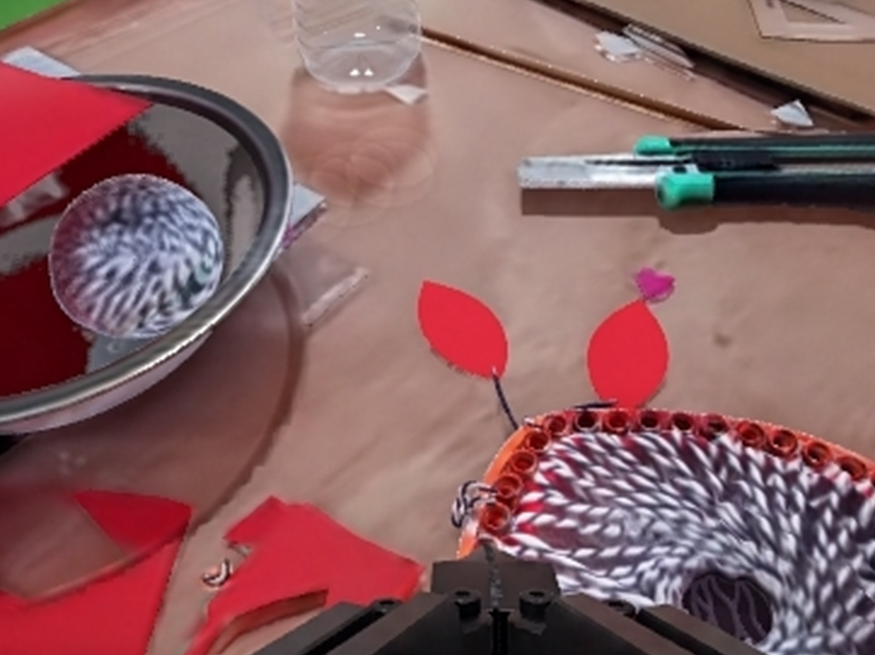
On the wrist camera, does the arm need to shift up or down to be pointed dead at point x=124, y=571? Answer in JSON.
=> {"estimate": "down"}
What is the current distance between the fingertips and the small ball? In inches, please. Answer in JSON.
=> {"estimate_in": 5.1}
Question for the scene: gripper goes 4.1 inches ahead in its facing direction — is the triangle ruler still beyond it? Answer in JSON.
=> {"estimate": true}
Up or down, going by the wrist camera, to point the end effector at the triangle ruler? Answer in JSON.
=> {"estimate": "up"}
